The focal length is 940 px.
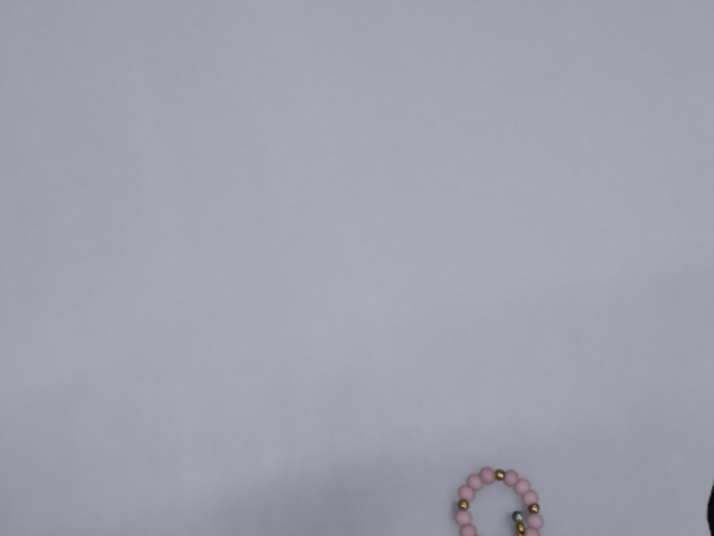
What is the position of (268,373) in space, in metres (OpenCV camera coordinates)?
(-0.026, 0.032, 0.280)

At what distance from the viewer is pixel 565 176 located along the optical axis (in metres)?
0.329

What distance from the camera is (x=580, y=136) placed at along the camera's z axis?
13.28 inches

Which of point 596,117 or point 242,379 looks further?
point 596,117

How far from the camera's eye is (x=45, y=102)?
1.019 ft

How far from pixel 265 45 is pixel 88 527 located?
17.5 cm

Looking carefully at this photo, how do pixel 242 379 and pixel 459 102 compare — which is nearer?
pixel 242 379

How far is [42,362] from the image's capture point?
0.272 m

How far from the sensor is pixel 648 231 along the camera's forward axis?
0.323 m

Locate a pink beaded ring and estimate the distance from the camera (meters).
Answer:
(468,530), 0.263 meters

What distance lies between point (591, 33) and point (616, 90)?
0.027m

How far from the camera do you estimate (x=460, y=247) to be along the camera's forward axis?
0.310m

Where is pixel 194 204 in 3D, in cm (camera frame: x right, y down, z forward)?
(-5.2, -2.1, 30.2)

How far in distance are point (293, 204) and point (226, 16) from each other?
0.081m

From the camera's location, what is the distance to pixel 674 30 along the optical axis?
1.205 feet

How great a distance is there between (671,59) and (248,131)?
0.166 meters

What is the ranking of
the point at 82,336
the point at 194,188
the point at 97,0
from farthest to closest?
the point at 97,0, the point at 194,188, the point at 82,336

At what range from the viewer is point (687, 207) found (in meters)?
0.330
